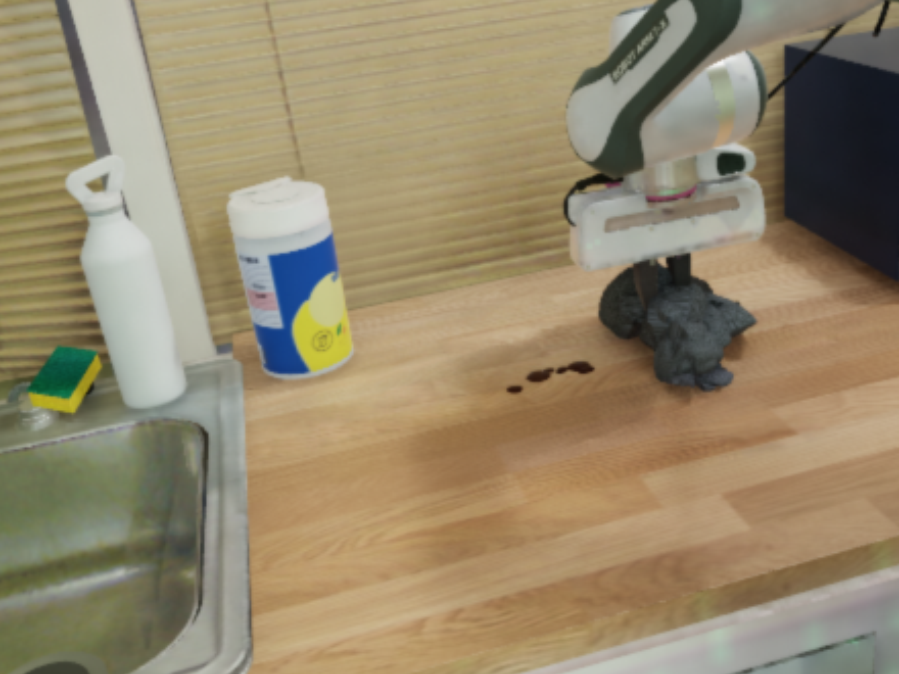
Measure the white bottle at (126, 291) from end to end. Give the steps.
Actual span ≈ 21.9 cm
Edges: (105, 210), (156, 406)
Apparent span = √((156 - 105)² + (406 - 210)²) = 203 px
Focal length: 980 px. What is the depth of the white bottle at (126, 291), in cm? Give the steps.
Distance = focal length × actual span / apparent span = 980 × 21.9 / 203 = 105.7 cm
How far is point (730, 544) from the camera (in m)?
0.742
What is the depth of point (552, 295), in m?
1.224
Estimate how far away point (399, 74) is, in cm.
120.3
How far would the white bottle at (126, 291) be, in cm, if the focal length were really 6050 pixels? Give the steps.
Distance = focal length × actual span / apparent span = 6050 × 21.9 / 203 = 652.7 cm
